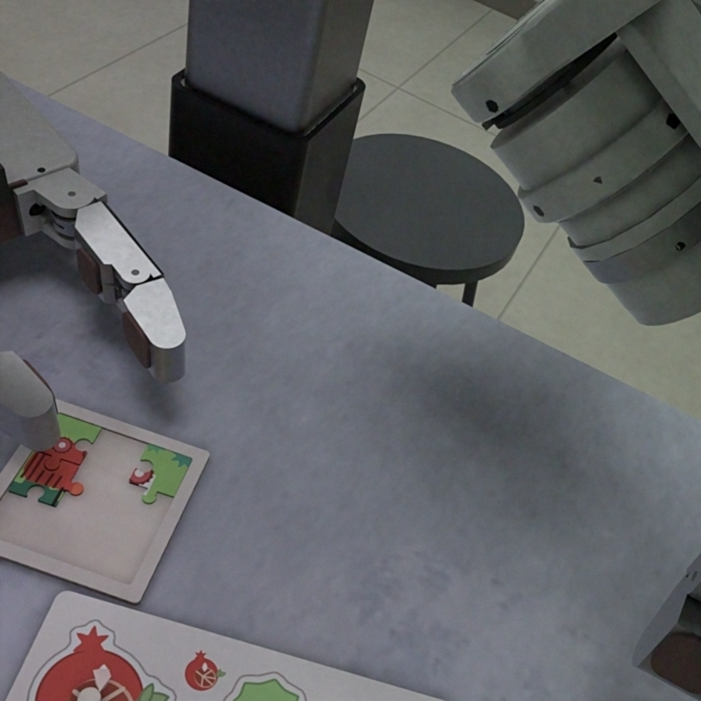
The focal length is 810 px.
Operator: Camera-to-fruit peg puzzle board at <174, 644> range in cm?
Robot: 43.1 cm
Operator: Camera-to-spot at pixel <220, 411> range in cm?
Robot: 54.5 cm
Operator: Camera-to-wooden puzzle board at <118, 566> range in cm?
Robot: 45.8 cm
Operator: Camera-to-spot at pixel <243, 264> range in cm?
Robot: 64.3 cm
